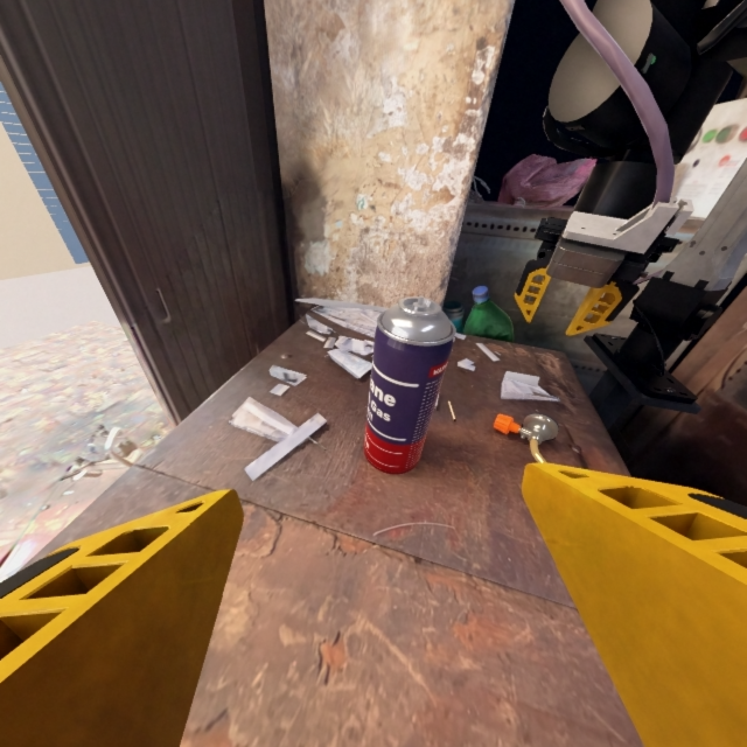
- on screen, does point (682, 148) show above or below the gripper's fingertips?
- In the picture, point (682, 148) is above the gripper's fingertips.
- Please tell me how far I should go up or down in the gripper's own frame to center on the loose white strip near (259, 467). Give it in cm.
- Move 12.7 cm down.
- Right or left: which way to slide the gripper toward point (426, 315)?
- Right, judging by the image.
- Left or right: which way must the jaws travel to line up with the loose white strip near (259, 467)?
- Left, that's it.
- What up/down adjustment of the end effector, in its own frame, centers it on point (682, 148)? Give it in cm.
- It's 14.5 cm up in the gripper's frame.
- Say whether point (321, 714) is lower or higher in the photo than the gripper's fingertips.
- Point (321, 714) is lower in the photo.
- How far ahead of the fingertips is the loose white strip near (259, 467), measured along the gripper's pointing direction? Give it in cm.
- Something like 15.6 cm.
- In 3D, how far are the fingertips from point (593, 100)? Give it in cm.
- The fingertips are 26.9 cm from point (593, 100).
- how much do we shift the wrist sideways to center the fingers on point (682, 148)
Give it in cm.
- About 24.0 cm to the right, I think.
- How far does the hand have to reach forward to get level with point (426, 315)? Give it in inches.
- Close to 5.1 in.
